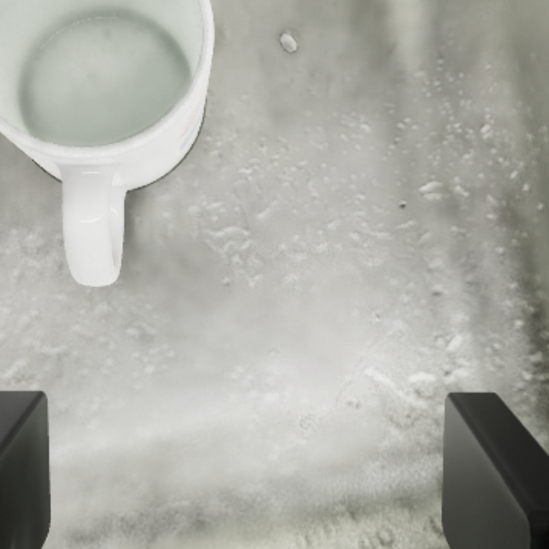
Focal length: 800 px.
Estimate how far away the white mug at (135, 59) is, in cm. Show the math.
Actual size: about 7.4 cm
Edge pixels: (4, 136), (213, 15)
Size in pixels = sqrt((213 - 4)^2 + (136 - 15)^2) = 241 px
Distance = focal length * actual size / size in pixels = 800 * 7.4 / 241 = 24.6 cm
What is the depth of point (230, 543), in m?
0.323
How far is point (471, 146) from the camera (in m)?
0.345
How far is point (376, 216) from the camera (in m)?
0.347
